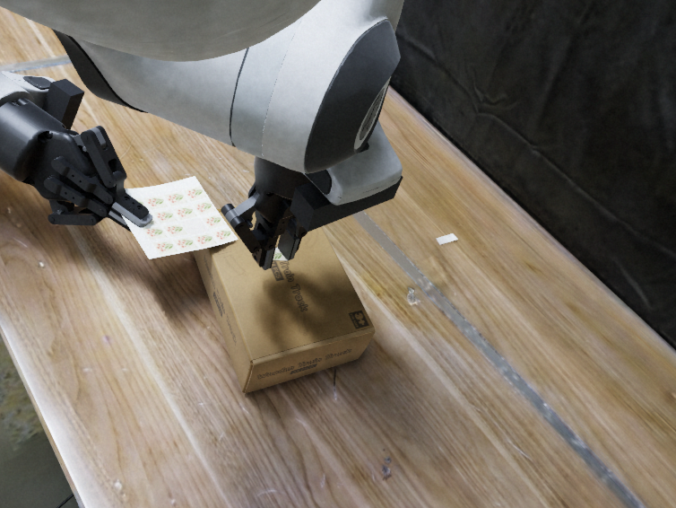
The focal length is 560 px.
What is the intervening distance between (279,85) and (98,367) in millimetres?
422

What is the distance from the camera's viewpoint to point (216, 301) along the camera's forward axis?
0.63 meters

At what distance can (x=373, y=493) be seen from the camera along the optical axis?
567mm

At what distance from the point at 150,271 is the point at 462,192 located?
0.50 meters

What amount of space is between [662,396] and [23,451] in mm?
1326

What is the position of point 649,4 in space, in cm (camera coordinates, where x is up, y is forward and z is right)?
(30.2, 67.7, 37.9)

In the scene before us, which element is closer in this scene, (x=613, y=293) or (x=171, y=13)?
(x=171, y=13)

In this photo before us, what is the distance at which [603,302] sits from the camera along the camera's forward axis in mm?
821

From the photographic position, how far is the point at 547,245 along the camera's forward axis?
87.0 cm

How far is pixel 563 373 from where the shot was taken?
0.72 meters

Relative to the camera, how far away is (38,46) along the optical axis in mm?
877

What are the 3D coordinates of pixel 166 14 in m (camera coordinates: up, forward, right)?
(0.038, 0.089, -0.027)

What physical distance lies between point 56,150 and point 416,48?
0.69m

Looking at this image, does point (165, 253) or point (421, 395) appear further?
point (421, 395)

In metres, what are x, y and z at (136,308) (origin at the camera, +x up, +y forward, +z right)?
(-0.062, 0.633, -0.229)

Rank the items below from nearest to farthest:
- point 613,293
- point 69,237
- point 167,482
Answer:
point 167,482, point 69,237, point 613,293

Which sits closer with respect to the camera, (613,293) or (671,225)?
(671,225)

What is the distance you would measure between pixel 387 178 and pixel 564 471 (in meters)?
0.43

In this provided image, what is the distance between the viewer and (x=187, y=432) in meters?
0.56

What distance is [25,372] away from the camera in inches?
21.99

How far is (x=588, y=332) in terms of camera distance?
2.545 ft

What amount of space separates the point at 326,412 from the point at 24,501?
1.01 meters

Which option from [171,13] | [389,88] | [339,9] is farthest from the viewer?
[389,88]
